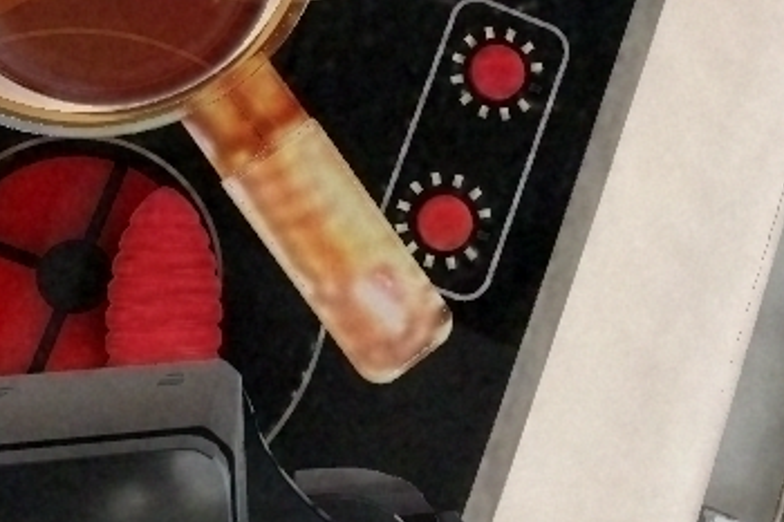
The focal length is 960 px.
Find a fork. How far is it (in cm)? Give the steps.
Position in the image: (184, 285)
Edge pixels: (114, 276), (216, 276)
Span in the image = 216 - 114 = 102 px
Actual span ~ 2.0 cm
Distance = focal length * actual span / span in the image = 960 * 2.0 / 102 = 18.8 cm
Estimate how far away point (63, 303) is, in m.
0.203
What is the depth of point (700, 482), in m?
0.223
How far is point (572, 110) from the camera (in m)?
0.224
